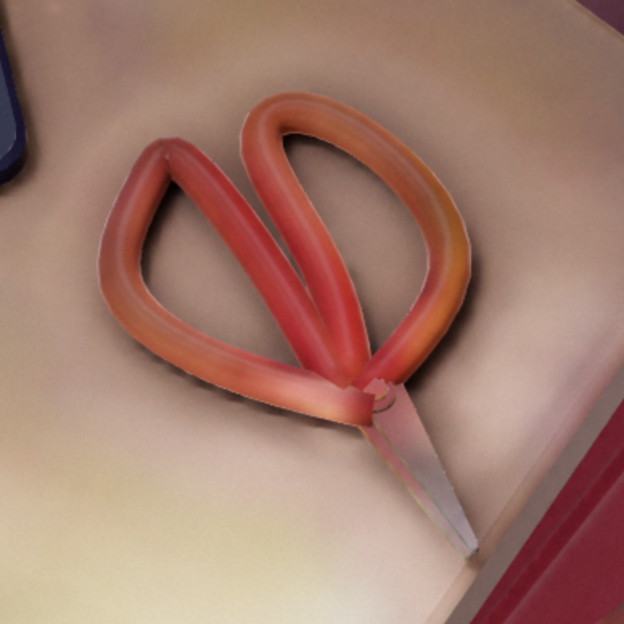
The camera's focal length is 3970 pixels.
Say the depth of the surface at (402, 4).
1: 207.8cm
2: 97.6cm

2

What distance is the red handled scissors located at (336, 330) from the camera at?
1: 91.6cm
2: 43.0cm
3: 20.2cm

1

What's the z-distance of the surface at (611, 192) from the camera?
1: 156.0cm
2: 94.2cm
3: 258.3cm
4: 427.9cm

2

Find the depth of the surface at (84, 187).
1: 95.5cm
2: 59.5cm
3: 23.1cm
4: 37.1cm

1

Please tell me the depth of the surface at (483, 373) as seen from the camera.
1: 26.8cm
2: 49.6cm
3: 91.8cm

3

